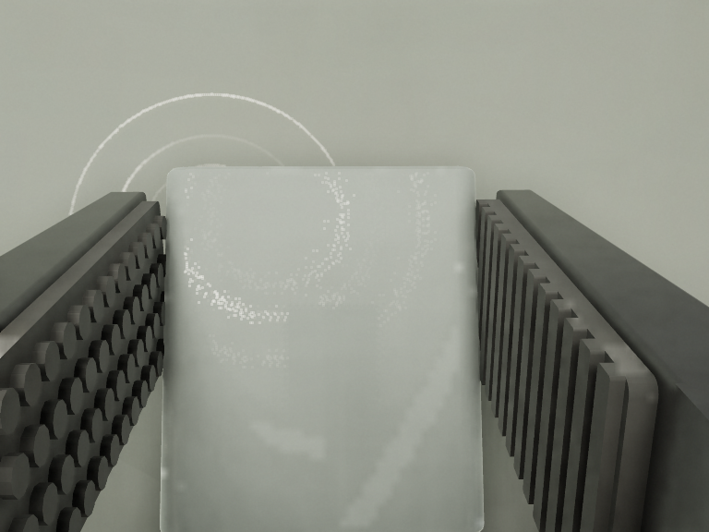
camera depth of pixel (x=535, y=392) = 6.9 cm
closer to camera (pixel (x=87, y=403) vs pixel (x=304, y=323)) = pixel (x=87, y=403)
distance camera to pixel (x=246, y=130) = 14.8 cm
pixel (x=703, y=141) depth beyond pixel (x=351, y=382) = 5.8 cm
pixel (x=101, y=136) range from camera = 14.6 cm
